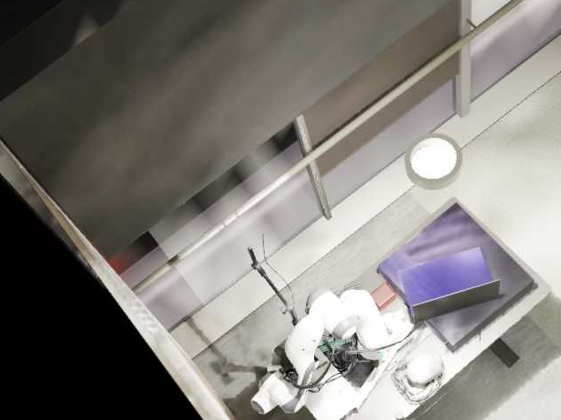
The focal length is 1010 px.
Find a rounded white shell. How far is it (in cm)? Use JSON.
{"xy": [416, 373], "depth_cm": 416.4}
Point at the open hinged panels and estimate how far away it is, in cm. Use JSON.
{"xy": [470, 281], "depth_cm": 420.7}
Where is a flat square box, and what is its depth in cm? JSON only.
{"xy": [516, 282], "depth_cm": 417.9}
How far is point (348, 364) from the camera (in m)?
4.310
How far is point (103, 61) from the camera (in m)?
3.302
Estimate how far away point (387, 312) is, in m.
4.316
